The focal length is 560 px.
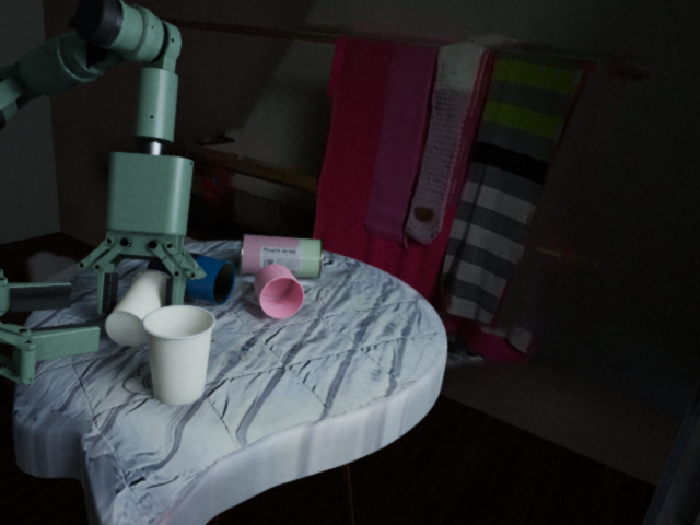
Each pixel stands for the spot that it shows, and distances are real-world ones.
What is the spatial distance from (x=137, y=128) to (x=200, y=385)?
0.314m

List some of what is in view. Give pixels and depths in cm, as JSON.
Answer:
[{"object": "white paper cup", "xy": [173, 370], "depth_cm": 55.0}, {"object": "pink plastic cup", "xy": [277, 282], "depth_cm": 82.3}]

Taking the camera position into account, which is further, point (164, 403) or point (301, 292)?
point (301, 292)

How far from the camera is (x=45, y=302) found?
51.7 centimetres

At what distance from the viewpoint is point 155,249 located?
0.663 meters

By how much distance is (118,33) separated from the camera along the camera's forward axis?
1.990 feet

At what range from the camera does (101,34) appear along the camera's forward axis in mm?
597

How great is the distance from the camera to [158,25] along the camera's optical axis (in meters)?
0.643

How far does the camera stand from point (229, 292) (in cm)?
81.4

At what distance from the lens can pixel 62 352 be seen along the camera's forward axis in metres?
0.451

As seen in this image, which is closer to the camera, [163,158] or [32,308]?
[32,308]

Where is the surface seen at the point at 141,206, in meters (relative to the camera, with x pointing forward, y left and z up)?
(0.660, 0.247, 0.067)

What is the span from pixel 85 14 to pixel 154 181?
18.9 cm

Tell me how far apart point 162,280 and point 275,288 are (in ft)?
0.582

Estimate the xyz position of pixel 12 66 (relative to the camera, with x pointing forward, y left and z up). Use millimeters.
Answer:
(761, 462, 269)

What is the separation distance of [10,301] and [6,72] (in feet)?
1.446

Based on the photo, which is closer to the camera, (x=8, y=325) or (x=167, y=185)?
(x=8, y=325)

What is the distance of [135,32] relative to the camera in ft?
2.038
